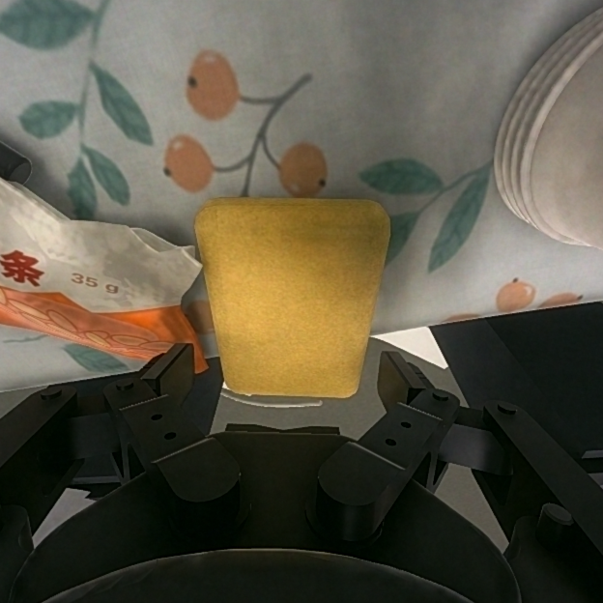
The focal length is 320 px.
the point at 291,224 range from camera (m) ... 0.11
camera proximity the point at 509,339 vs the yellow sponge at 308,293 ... yellow sponge at 308,293
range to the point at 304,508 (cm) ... 6
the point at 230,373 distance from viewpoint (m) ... 0.16
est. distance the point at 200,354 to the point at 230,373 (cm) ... 3
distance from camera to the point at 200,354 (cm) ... 17
